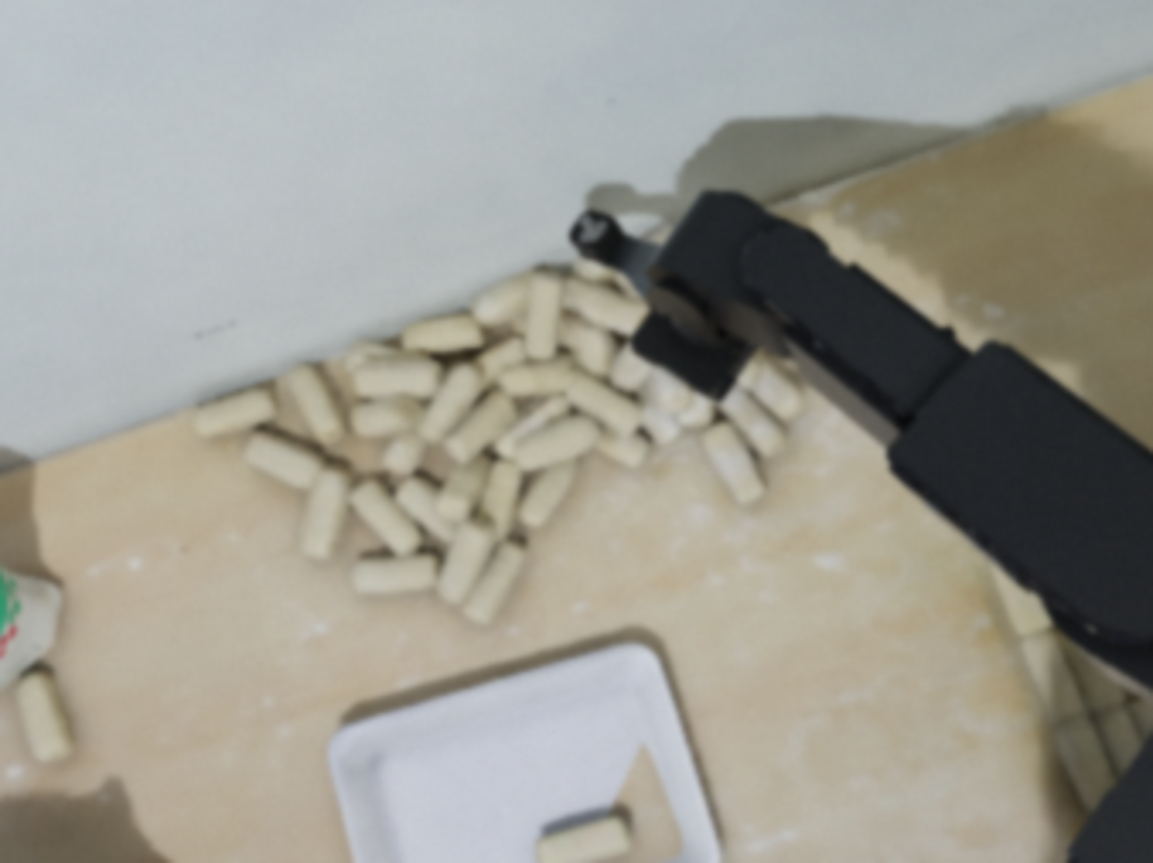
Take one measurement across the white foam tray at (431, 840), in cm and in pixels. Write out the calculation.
Actual size ≈ 24.4 cm
Opposite edges: (351, 854), (691, 757)
Size in pixels = √((691 − 351)² + (854 − 757)²) = 354 px
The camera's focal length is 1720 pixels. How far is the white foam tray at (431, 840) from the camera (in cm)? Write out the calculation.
Depth = focal length × actual size ÷ size in pixels = 1720 × 24.4 ÷ 354 = 118.6 cm
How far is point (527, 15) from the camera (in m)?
0.949
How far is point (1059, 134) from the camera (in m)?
1.281
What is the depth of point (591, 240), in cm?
111.5
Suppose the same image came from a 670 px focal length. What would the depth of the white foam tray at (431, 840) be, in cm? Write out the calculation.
Depth = focal length × actual size ÷ size in pixels = 670 × 24.4 ÷ 354 = 46.2 cm
